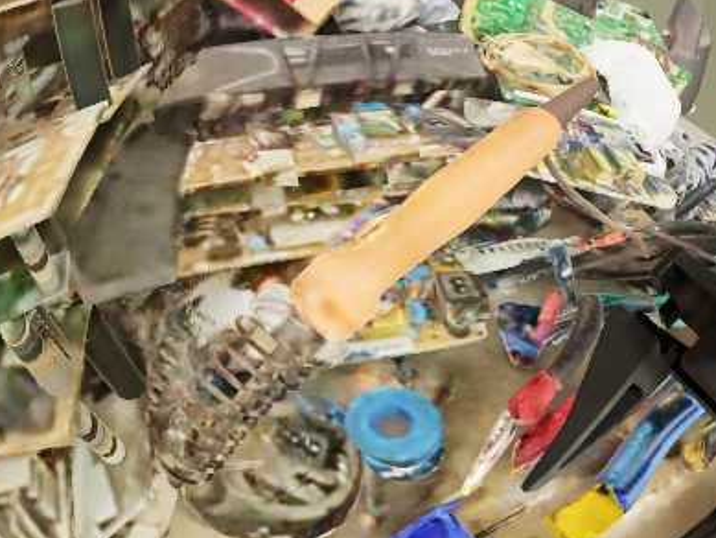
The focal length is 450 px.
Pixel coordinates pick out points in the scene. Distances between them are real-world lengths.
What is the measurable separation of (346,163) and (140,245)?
0.367ft

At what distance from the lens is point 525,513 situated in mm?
203

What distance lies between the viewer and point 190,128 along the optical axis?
256mm

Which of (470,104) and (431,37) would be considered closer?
(431,37)

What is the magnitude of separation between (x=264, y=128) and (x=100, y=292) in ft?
0.43

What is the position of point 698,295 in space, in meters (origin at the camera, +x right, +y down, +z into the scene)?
(0.113, 0.010, 0.118)

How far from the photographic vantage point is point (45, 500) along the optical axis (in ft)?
0.45

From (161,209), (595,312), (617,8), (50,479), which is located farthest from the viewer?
(617,8)

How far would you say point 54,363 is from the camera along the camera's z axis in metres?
0.14

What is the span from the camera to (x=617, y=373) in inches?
4.79

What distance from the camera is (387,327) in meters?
0.25

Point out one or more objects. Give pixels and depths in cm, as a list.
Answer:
- dark grey plastic panel (289,70): 23.6 cm
- dark round scrap (288,472): 22.6 cm
- orange soldering iron (348,293): 14.9 cm

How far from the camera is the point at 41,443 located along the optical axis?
0.447 ft

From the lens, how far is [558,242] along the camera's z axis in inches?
12.32

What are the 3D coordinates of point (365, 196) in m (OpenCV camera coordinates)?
(0.004, -0.043, 0.262)

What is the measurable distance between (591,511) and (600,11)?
1.464ft

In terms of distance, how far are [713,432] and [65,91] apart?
0.39 meters

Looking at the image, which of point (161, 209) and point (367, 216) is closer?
point (161, 209)
